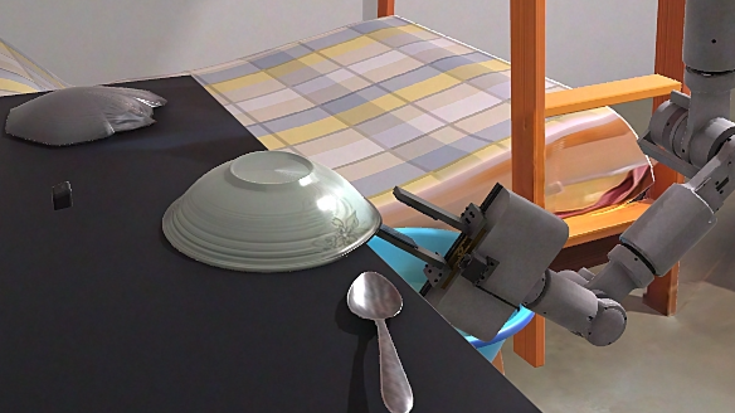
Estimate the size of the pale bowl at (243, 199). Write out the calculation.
Actual span ≈ 20.8 cm
Edge pixels: (164, 211), (380, 211)
Span in the image = 380 - 164 = 216 px
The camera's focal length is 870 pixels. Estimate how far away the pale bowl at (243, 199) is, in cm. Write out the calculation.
Distance = focal length · actual span / span in the image = 870 · 20.8 / 216 = 83.8 cm
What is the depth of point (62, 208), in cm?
84.7
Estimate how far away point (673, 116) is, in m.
1.119
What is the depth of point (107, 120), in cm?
102.1
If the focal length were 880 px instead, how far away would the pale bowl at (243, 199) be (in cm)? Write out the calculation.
Distance = focal length · actual span / span in the image = 880 · 20.8 / 216 = 84.7 cm
